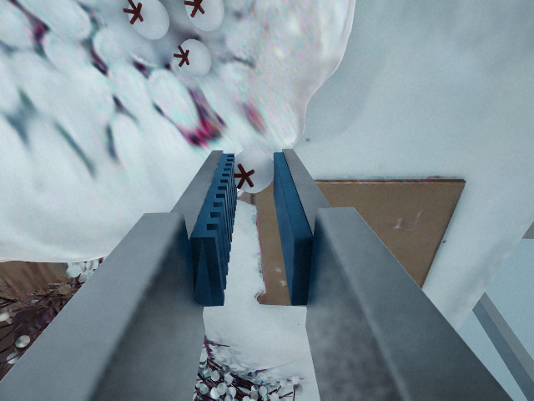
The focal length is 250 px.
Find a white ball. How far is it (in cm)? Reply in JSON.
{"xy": [148, 18], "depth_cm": 9.4}
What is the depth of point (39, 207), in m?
0.08
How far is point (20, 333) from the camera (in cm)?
30.2
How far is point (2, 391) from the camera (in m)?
0.02
